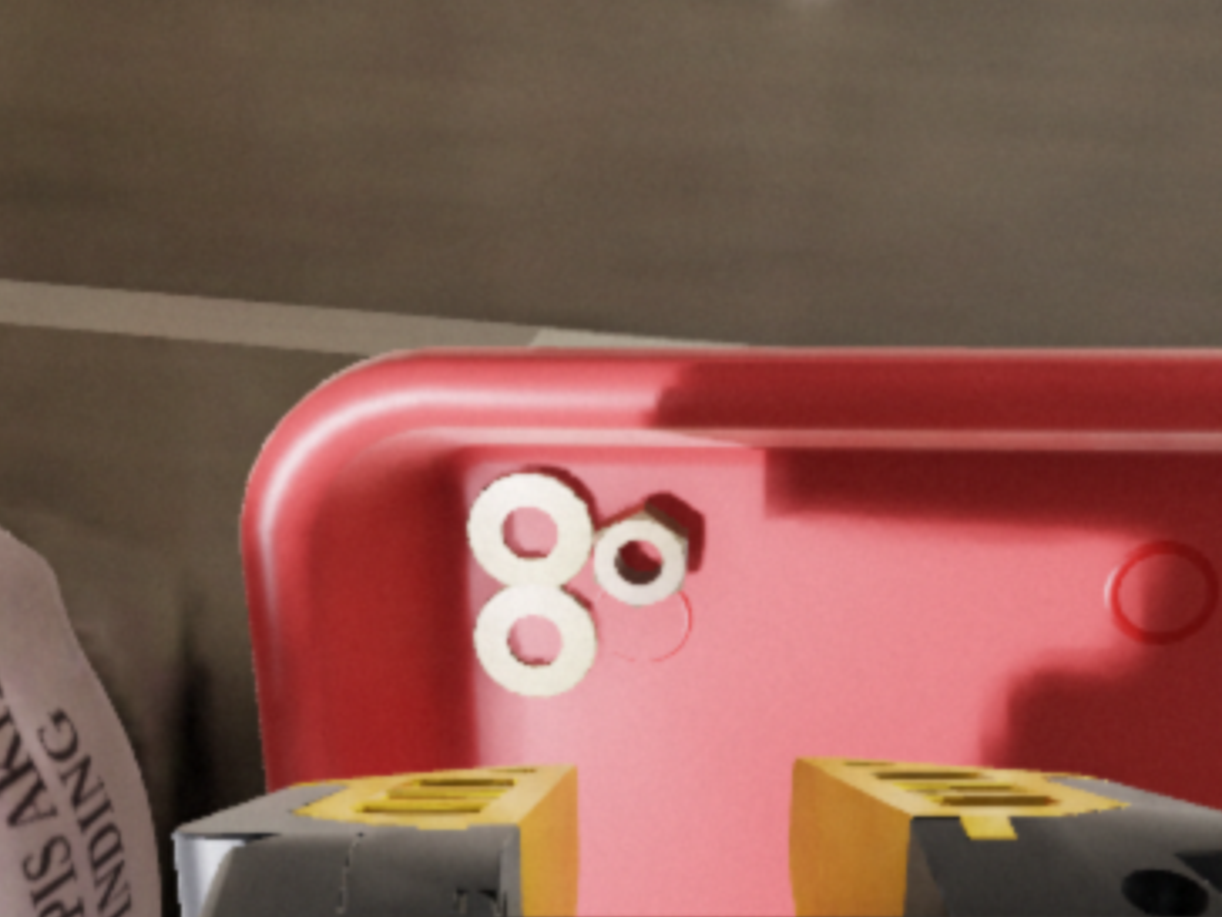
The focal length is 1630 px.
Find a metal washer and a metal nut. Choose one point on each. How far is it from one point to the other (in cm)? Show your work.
Metal washer: pixel (498, 502), depth ≈ 24.2 cm
Metal nut: pixel (676, 539), depth ≈ 23.7 cm
Difference in the image plane ≈ 2.7 cm
Depth difference = 24.2 - 23.7 = 0.5 cm
Straight-line distance = √(difference in the image plane² + depth difference²) = √(2.7² + 0.5²) = 2.7 cm
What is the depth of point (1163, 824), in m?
0.12
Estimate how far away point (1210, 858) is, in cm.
11.8
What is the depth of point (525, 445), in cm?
23.9
